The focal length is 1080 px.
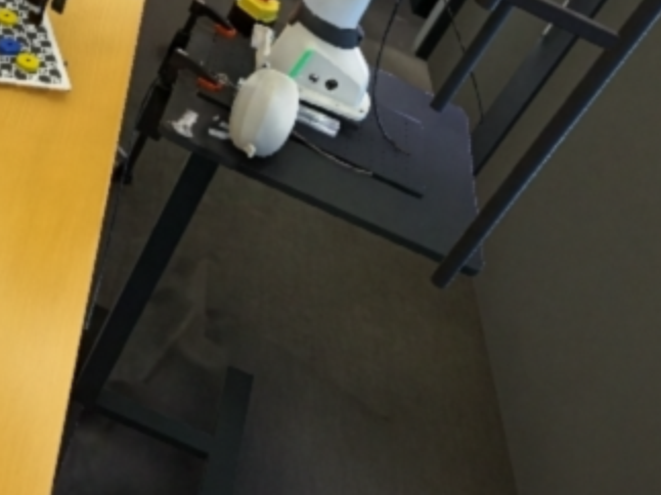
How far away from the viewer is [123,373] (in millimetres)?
2765

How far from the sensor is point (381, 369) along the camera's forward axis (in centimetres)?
331.8

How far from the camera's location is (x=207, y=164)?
83.06 inches

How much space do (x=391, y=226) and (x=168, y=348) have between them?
3.960 feet

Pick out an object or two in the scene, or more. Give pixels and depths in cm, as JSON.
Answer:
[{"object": "white rounded shell", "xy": [260, 131], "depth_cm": 175.6}]

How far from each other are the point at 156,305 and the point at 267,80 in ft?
4.574

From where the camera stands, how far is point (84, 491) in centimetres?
242.8

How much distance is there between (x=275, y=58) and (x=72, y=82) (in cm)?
40.6

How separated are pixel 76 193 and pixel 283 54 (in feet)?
1.910

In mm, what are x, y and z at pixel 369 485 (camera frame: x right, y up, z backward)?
(103, -646, -2912)

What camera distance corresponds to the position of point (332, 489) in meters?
2.832

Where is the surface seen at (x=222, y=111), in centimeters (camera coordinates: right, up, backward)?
(-19.3, 24.0, -190.9)

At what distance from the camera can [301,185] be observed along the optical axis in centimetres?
184.9

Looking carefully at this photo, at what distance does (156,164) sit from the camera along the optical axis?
139.07 inches

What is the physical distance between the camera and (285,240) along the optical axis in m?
3.575
